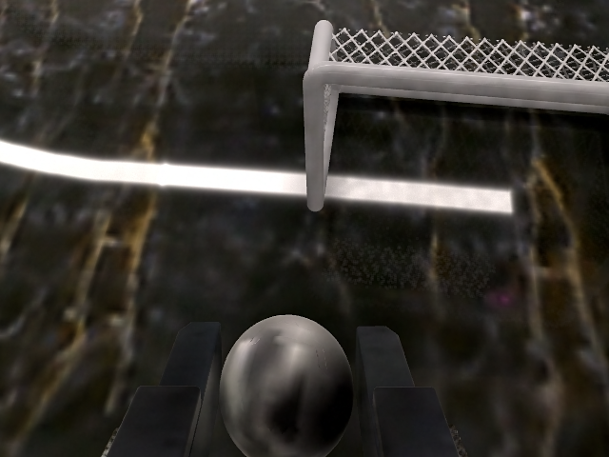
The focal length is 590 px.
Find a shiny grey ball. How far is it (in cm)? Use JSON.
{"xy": [273, 374], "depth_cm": 11.6}
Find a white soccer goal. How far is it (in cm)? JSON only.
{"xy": [561, 95], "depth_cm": 14.5}
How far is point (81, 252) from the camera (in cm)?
20.3
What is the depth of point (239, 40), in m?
0.26
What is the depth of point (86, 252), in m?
0.20
